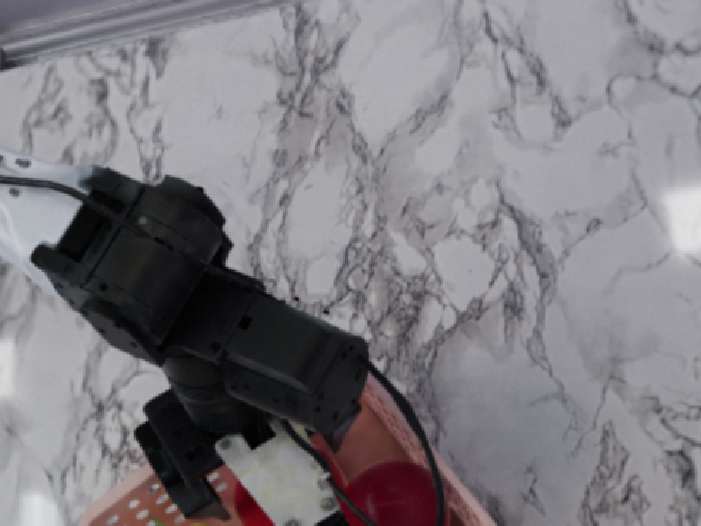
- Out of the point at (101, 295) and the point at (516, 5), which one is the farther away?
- The point at (516, 5) is further away.
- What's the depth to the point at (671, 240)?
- 1.17 m, roughly.
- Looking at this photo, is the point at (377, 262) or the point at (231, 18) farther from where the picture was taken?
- The point at (231, 18).
